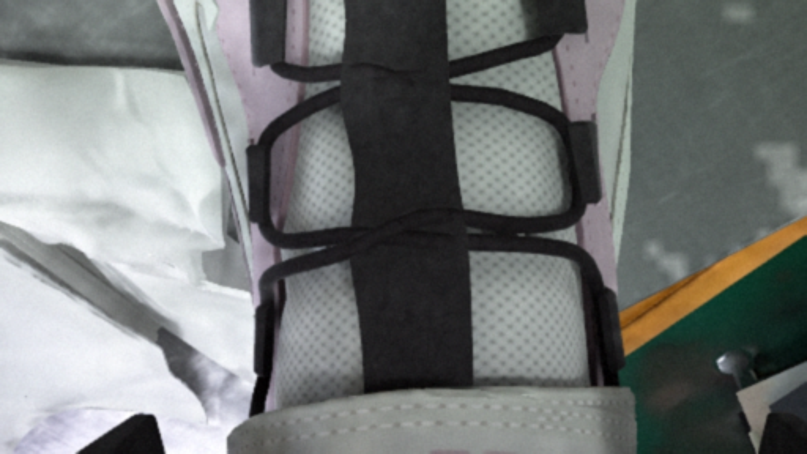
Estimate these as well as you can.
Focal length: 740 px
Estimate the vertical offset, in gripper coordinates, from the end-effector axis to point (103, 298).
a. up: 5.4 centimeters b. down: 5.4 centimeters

b. down: 5.4 centimeters

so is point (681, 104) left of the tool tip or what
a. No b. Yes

a. No

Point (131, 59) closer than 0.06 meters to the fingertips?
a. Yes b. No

b. No

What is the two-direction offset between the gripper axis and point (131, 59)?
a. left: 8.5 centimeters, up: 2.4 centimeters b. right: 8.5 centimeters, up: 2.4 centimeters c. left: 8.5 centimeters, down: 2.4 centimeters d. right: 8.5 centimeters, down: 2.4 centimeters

a. left: 8.5 centimeters, up: 2.4 centimeters

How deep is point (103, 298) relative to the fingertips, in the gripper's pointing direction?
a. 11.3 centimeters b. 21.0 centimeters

a. 11.3 centimeters

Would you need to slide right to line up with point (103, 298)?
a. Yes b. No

b. No

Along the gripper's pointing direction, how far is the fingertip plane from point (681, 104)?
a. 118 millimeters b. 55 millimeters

a. 118 millimeters

